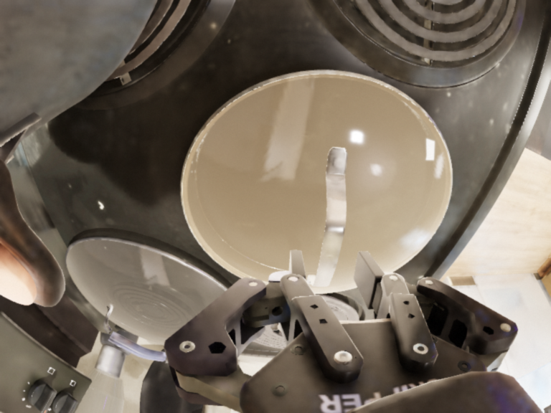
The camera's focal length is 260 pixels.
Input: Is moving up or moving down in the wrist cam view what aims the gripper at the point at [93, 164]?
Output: Up
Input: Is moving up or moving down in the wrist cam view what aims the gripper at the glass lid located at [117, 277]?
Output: Down
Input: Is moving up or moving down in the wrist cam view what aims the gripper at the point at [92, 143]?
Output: Up
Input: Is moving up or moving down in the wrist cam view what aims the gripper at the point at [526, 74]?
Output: Up
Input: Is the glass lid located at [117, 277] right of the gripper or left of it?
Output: Left
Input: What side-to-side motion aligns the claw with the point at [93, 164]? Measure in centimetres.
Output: 21.7 centimeters to the left
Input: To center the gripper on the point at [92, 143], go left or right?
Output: Left
